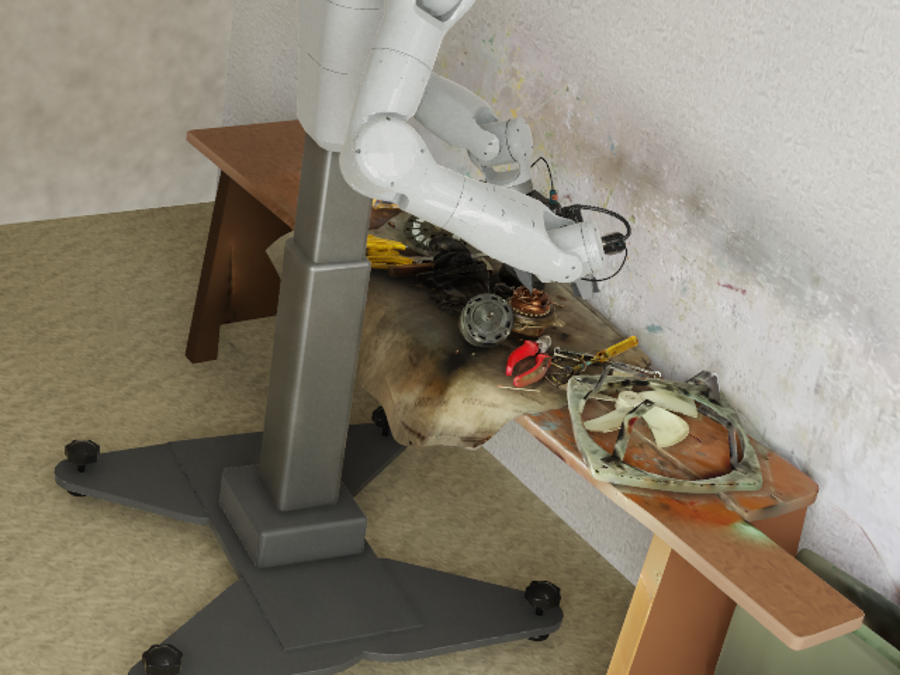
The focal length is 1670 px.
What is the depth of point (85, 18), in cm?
401.6
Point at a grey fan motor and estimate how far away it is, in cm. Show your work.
Pixel: (480, 329)
Edges: (458, 320), (513, 320)
Apparent span = 513 − 458 = 55 px
True span ≈ 9.6 cm
Depth = focal length × true span ÷ apparent span = 1670 × 9.6 ÷ 55 = 291.5 cm
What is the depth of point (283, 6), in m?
4.012
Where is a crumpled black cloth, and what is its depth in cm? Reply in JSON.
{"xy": [453, 293], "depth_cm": 307.3}
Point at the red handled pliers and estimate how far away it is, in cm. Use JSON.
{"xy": [540, 366], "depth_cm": 286.1}
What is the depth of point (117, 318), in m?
3.816
